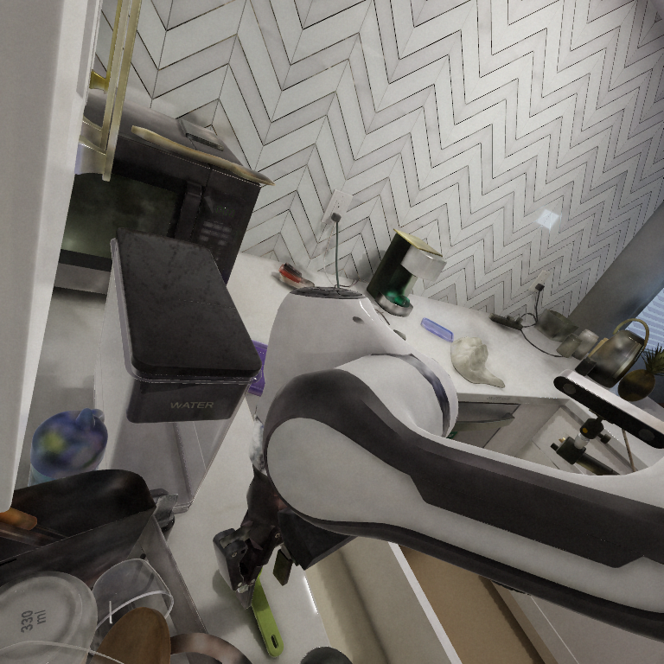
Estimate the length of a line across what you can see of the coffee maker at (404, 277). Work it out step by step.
Physical span ≈ 25.3 cm
Endpoints: (387, 311), (420, 249)
Apparent span = √((420 - 387)² + (311 - 249)²) = 70 px
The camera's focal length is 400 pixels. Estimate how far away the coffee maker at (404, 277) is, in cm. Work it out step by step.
Distance from the camera = focal length × physical span / apparent span = 400 × 25.3 / 70 = 144.6 cm
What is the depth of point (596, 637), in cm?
141.7
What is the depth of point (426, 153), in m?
1.41
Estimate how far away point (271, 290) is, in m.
1.20
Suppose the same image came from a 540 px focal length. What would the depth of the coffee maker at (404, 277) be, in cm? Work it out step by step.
Distance from the camera = focal length × physical span / apparent span = 540 × 25.3 / 70 = 195.2 cm
